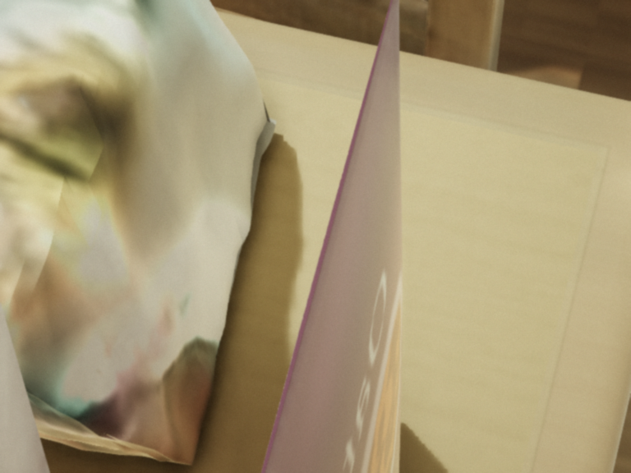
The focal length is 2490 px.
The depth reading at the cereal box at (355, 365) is 64 centimeters.
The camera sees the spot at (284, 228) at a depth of 89 centimeters.
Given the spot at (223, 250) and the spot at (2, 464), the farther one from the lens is the spot at (223, 250).
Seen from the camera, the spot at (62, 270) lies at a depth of 75 centimeters.
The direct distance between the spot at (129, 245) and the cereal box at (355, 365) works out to 17 centimeters.
